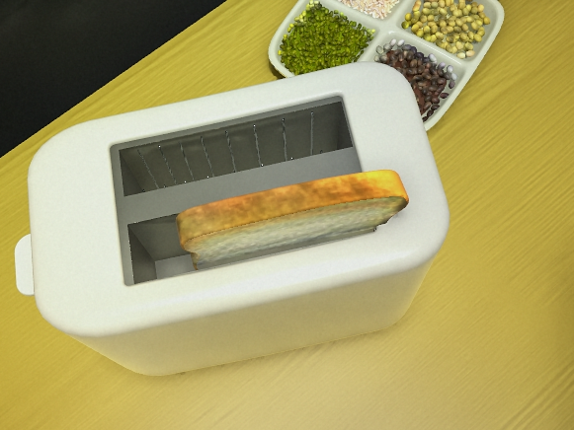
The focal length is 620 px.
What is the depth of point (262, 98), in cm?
35.0
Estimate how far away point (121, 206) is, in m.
0.336
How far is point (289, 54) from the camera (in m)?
0.533
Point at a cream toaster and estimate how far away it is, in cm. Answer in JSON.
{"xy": [188, 321], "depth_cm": 32.1}
